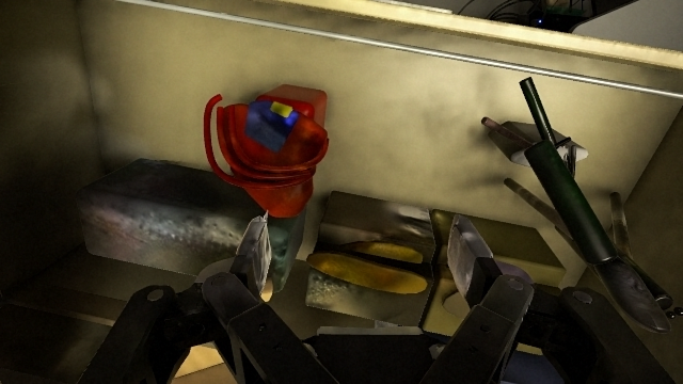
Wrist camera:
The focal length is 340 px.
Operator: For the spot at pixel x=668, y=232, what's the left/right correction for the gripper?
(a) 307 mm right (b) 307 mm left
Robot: a
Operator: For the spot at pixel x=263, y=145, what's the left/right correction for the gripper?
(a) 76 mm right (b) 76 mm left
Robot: b
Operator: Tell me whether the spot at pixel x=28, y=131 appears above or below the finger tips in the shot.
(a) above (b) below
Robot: a
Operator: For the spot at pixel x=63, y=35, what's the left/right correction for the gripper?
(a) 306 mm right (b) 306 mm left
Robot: b
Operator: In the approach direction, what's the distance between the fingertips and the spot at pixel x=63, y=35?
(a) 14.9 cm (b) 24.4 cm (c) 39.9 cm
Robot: b
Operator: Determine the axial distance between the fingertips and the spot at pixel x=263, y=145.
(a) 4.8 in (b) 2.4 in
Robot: a
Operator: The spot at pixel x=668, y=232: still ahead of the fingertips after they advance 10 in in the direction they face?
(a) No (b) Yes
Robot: a
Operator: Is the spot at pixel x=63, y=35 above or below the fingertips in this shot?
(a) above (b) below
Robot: a
